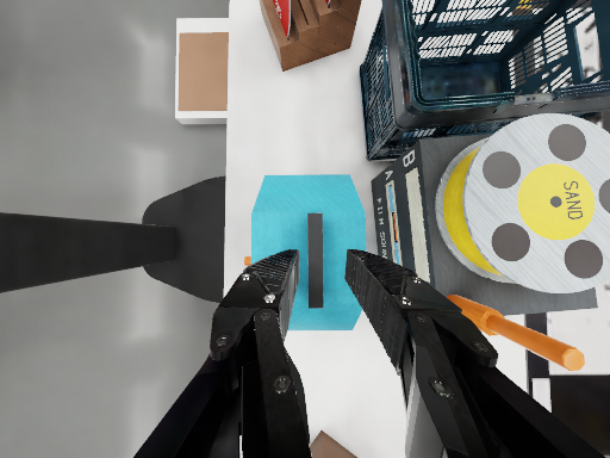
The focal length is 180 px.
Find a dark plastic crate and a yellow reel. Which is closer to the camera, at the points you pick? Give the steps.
Dark plastic crate: pixel (397, 97), depth ≈ 24.5 cm
Yellow reel: pixel (535, 198), depth ≈ 17.2 cm
Compare the depths: 17.2 < 24.5
Closer: yellow reel
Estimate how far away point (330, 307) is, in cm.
18.3
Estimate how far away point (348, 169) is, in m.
0.38
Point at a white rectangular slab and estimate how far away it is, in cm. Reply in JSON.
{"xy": [195, 25], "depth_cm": 110.5}
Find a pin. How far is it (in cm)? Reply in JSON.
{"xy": [500, 327], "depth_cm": 15.1}
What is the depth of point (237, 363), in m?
0.07
